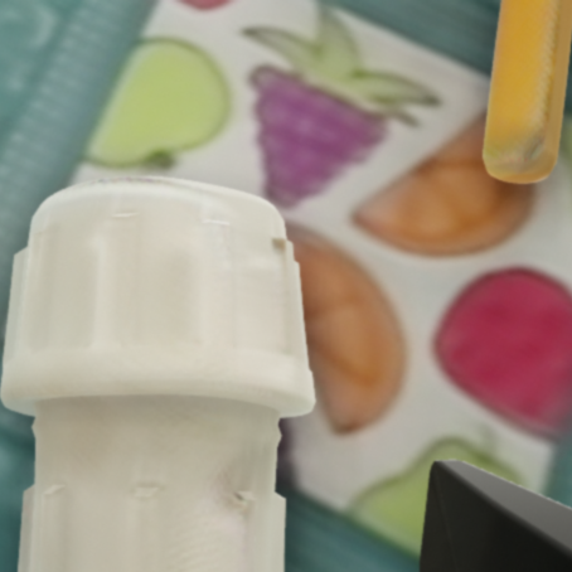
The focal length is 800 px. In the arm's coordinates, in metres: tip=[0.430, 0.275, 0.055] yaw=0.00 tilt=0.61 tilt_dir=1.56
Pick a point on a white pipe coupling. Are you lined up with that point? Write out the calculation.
White pipe coupling: at (169, 284)
Spot straight below the gripper: (133, 514)
Offset right in the image ≈ 0.004 m
Offset up in the image ≈ 0.026 m
Image right, in the arm's axes = (cos(yaw), sin(yaw)) = (cos(0.00), sin(0.00)) = (1.000, 0.000)
Image up, in the arm's axes = (-sin(yaw), cos(yaw)) = (0.000, 1.000)
Move = offset right * image right + offset up * image up = 0.004 * (1.000, 0.000) + 0.026 * (0.000, 1.000) = (0.004, 0.026) m
New position = tip + move = (0.430, 0.275) + (0.004, 0.026) = (0.434, 0.301) m
Length of the move = sqrt(0.004^2 + 0.026^2) = 0.026 m
Lined up (within 0.02 m)? 0.026 >= 0.02, so no
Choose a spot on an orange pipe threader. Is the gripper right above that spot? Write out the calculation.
Orange pipe threader: at (542, 86)
Spot straight below the gripper: (133, 514)
Offset right in the image ≈ 0.058 m
Offset up in the image ≈ 0.062 m
Image right, in the arm's axes = (cos(yaw), sin(yaw)) = (cos(0.00), sin(0.00)) = (1.000, 0.000)
Image up, in the arm's axes = (-sin(yaw), cos(yaw)) = (0.000, 1.000)
Move = offset right * image right + offset up * image up = 0.058 * (1.000, 0.000) + 0.062 * (0.000, 1.000) = (0.058, 0.062) m
New position = tip + move = (0.430, 0.275) + (0.058, 0.062) = (0.488, 0.337) m
Length of the move = sqrt(0.058^2 + 0.062^2) = 0.085 m
Lined up (within 0.02 m)? 0.085 >= 0.02, so no
